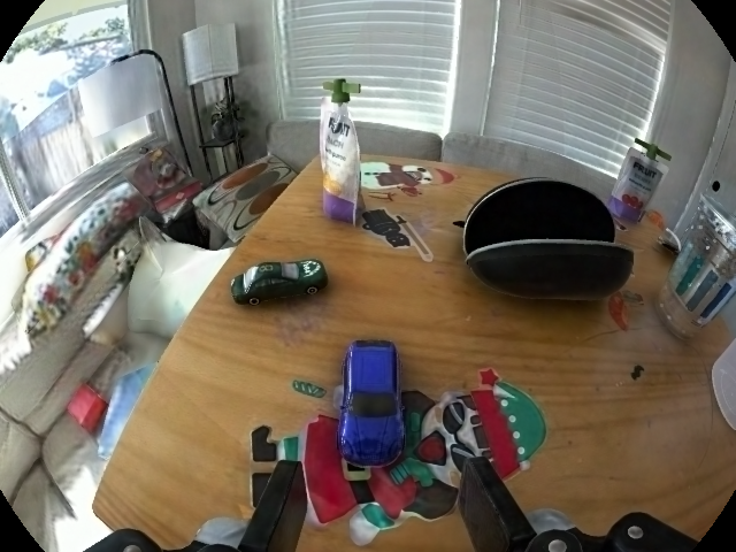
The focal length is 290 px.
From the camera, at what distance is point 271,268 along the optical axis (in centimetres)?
19.9

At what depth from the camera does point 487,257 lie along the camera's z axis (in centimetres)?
19.1

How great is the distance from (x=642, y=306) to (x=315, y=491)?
31.8 centimetres

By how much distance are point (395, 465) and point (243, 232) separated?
111.5 cm

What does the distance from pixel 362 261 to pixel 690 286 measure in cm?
30.7

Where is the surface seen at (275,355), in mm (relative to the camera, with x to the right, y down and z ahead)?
(-58, 50, 172)

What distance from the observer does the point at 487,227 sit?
0.798 feet

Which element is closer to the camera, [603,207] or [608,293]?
[608,293]

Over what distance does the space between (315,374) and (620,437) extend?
0.204m

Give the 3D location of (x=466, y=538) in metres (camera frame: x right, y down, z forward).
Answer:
(0.047, 0.125, 0.094)

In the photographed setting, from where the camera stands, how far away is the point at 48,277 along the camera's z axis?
561mm

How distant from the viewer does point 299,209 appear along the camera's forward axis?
300mm

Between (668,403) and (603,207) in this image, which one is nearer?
(668,403)

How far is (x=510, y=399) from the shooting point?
14.9cm

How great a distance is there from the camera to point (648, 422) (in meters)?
0.119

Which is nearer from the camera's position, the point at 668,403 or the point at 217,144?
the point at 668,403

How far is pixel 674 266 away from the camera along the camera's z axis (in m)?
0.172
